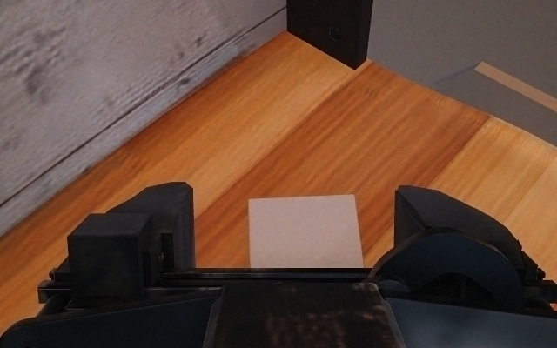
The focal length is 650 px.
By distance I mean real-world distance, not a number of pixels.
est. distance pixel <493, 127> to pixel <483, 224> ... 15.2 centimetres
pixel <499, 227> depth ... 13.2 centimetres
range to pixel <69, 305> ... 11.7 centimetres
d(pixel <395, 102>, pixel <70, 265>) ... 19.3 centimetres
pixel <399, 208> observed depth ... 16.0 centimetres
